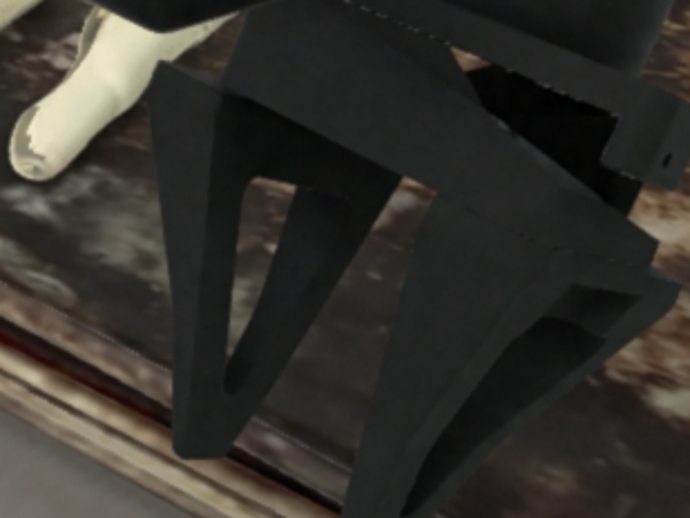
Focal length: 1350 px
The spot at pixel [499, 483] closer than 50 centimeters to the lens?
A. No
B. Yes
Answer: B
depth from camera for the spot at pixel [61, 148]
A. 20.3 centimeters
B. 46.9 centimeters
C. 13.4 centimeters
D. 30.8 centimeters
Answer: B
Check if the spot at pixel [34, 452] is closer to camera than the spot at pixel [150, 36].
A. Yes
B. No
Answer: A
